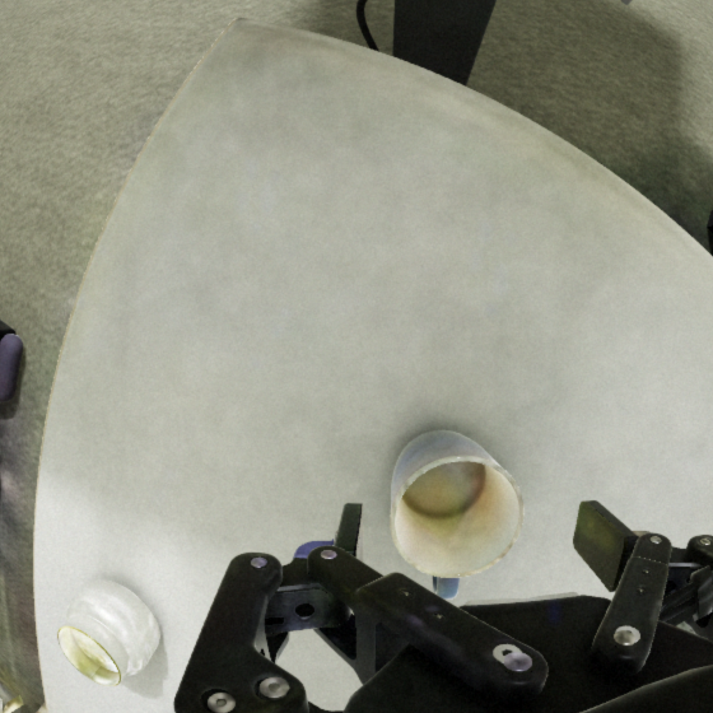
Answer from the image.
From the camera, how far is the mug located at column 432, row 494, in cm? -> 22.5
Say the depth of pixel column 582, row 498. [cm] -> 22.5
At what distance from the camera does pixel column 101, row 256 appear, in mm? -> 239
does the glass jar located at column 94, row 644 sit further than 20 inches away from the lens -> Nope
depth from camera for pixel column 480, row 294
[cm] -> 22.4
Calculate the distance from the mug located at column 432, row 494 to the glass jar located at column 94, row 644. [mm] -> 287
